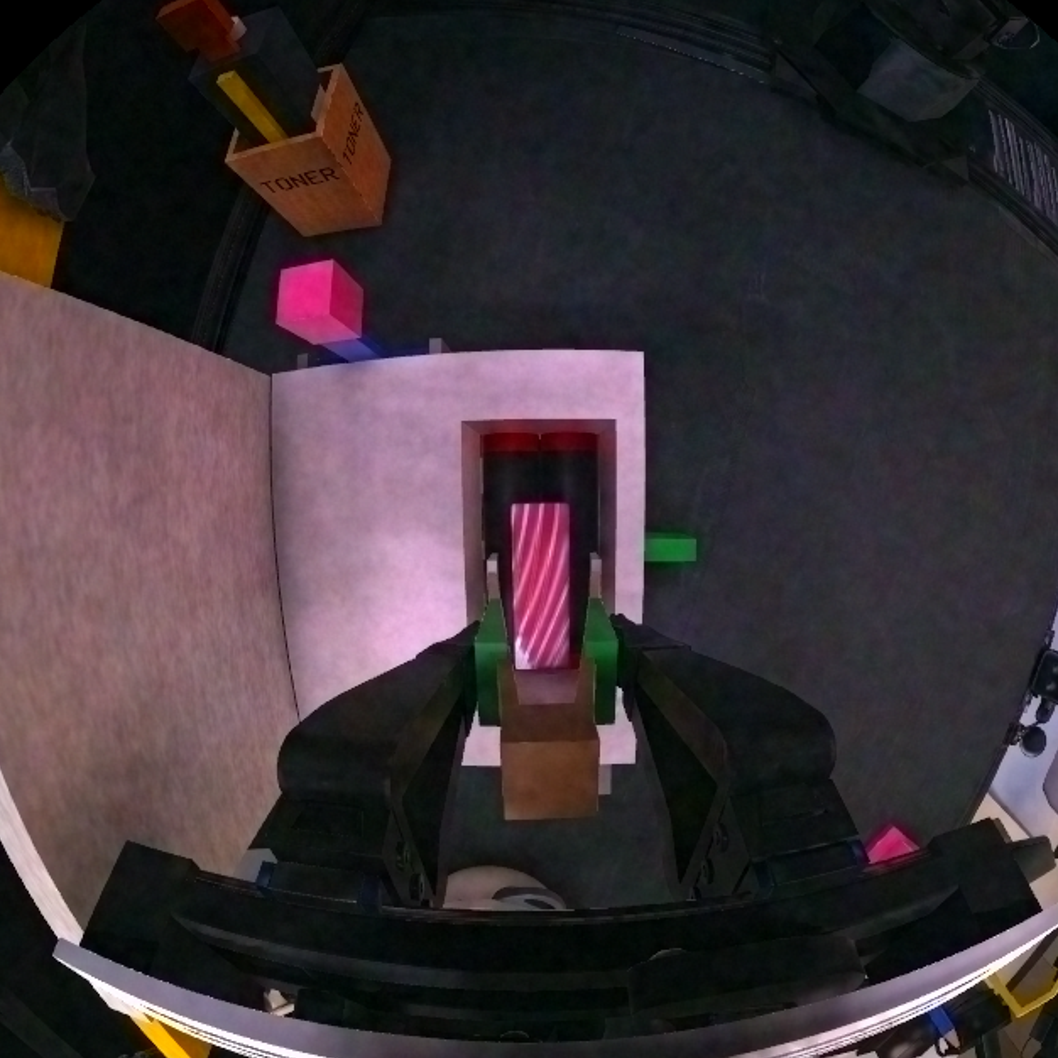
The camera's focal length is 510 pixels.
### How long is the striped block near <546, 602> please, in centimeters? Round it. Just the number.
8

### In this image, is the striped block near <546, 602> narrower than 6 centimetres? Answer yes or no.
Yes.

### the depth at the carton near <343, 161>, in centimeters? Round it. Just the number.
19

